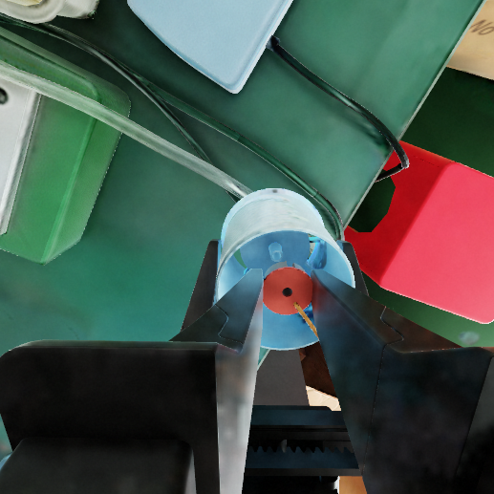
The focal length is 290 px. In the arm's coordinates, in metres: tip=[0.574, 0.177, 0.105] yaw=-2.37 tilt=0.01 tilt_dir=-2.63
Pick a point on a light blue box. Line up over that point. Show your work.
Light blue box: pixel (224, 7)
Where the gripper would land: (277, 252)
Gap right in the image ≈ -0.029 m
Gap up in the image ≈ 0.121 m
Image right, in the arm's axes = (cos(yaw), sin(yaw)) = (cos(-2.37), sin(-2.37)) = (-0.717, -0.697)
Image up, in the arm's axes = (-sin(yaw), cos(yaw)) = (0.697, -0.717)
Move = gap right × image right + gap up × image up = -0.029 × (-0.717, -0.697) + 0.121 × (0.697, -0.717) = (0.105, -0.067) m
Goal = tip + move = (0.574, 0.177) + (0.105, -0.067) = (0.679, 0.110) m
Distance to move = √(0.105² + (-0.067)²) = 0.125 m
Lined up to begin with (within 0.02 m)? 0.125 ≥ 0.02, so no
